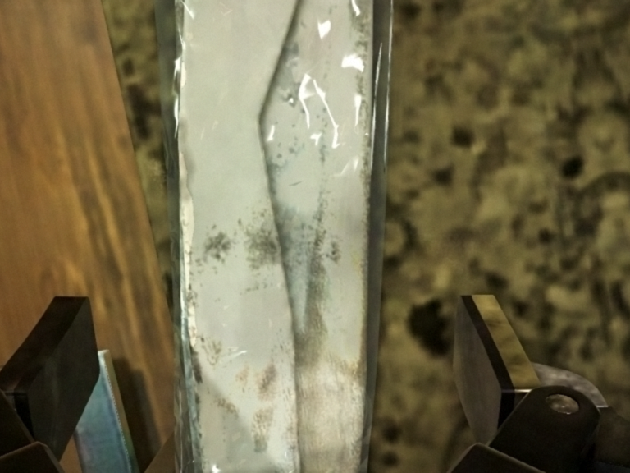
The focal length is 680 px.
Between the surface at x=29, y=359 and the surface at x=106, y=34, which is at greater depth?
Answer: The surface at x=106, y=34.
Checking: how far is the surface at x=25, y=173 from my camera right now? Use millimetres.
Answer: About 1038 millimeters.
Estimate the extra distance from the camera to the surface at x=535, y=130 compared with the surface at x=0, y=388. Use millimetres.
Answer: About 55 millimeters.
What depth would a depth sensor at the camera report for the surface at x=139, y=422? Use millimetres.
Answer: About 1059 millimeters.
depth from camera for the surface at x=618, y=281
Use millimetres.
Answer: About 172 millimeters.
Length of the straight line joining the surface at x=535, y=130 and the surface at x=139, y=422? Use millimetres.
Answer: About 1000 millimeters.
